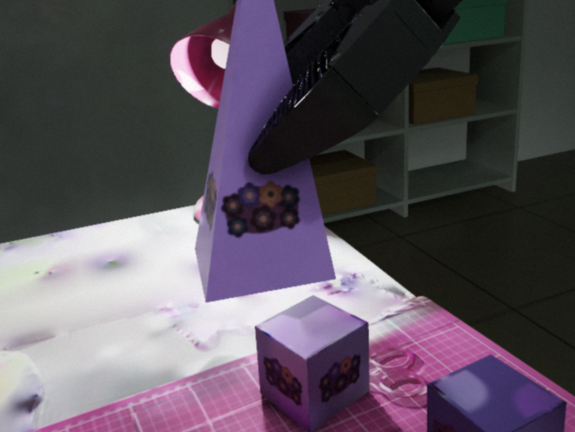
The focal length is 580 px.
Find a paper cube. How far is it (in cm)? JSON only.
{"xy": [324, 340], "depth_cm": 43.4}
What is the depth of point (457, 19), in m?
0.222
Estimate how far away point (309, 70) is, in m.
0.231
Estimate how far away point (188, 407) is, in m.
0.469
